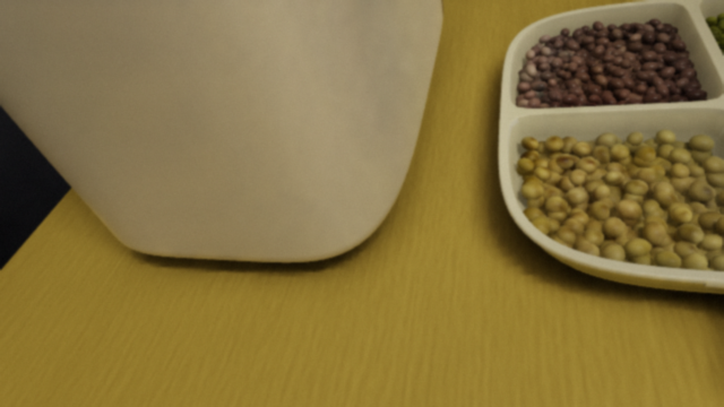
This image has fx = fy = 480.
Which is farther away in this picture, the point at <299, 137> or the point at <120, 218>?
the point at <120, 218>

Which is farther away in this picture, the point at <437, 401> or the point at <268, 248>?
the point at <268, 248>

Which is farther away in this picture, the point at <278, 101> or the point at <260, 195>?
the point at <260, 195>

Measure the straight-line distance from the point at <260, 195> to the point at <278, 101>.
1.3 inches

